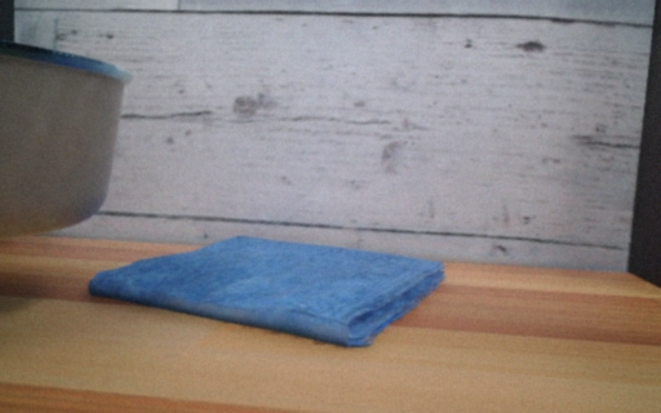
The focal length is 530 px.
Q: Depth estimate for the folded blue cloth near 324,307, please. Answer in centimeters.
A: Roughly 15.4cm.
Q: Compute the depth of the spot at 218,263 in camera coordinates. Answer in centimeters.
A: Roughly 21.2cm.
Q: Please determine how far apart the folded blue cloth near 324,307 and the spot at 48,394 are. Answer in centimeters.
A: Roughly 7.2cm.
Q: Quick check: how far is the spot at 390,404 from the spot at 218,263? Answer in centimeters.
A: Roughly 11.7cm.
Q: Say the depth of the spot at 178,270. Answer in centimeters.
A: Roughly 19.9cm.
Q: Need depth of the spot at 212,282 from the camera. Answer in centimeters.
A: Roughly 18.5cm.
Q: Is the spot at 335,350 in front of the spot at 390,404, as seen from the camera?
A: No.
